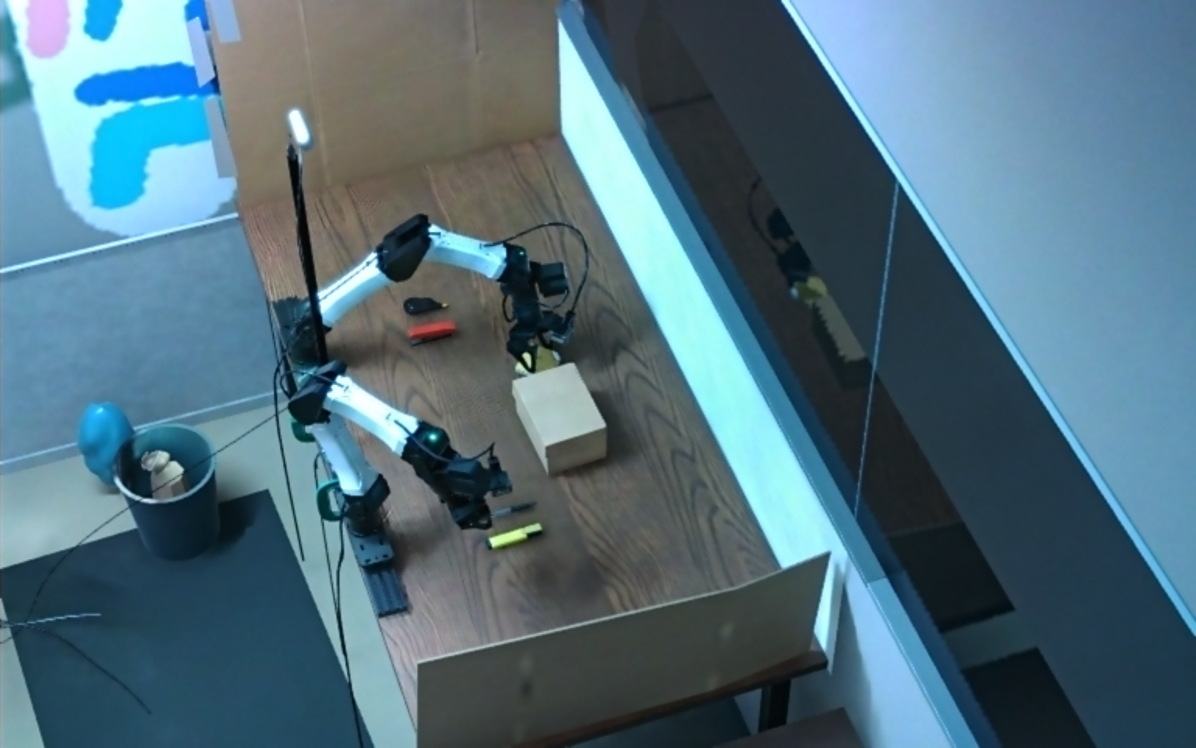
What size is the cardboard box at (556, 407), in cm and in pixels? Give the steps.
Real size ≈ 22.0 cm
Edge pixels: (539, 372), (584, 464)
Size in pixels = √((584 - 539)² + (464 - 372)²) = 102 px
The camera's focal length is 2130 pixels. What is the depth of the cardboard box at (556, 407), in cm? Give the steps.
Depth = focal length · real size / size in pixels = 2130 · 22.0 / 102 = 459.4 cm
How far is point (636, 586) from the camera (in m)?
4.295
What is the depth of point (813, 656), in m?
4.180
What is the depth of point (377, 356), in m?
4.718
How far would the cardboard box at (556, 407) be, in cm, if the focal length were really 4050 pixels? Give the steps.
Depth = focal length · real size / size in pixels = 4050 · 22.0 / 102 = 873.5 cm
